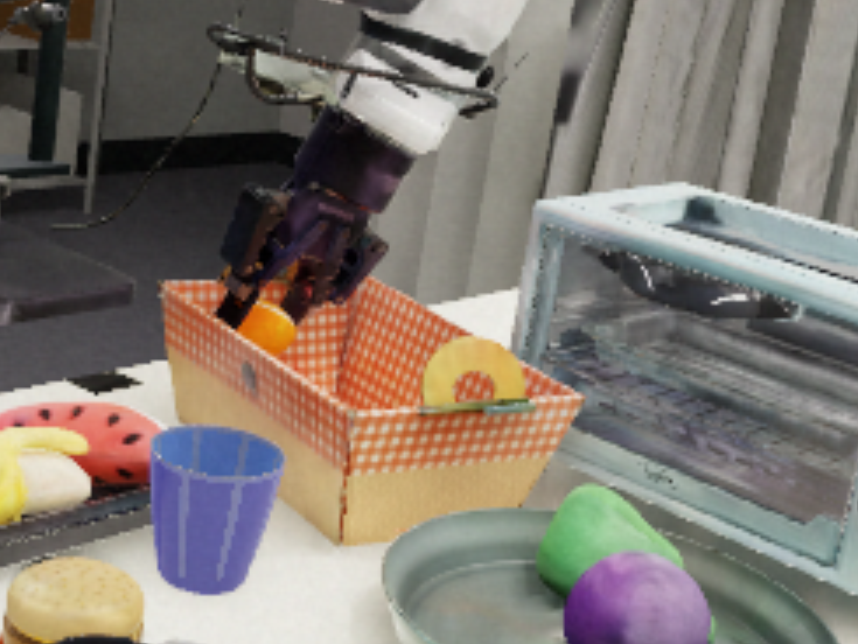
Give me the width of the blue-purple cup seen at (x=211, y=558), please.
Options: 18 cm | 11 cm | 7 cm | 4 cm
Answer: 7 cm
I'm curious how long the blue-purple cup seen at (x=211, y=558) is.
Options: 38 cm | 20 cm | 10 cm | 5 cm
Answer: 10 cm
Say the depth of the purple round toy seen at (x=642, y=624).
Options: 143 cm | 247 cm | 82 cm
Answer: 82 cm
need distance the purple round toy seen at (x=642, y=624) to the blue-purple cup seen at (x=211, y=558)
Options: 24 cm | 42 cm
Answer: 24 cm
